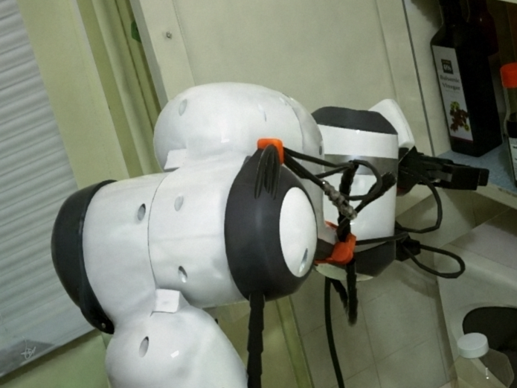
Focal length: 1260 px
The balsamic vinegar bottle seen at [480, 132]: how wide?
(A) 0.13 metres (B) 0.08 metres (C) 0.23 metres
(B)
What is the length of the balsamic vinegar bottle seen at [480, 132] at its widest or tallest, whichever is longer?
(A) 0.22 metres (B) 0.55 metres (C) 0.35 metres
(A)
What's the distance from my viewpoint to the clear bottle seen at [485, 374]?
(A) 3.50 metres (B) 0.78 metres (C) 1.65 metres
(C)
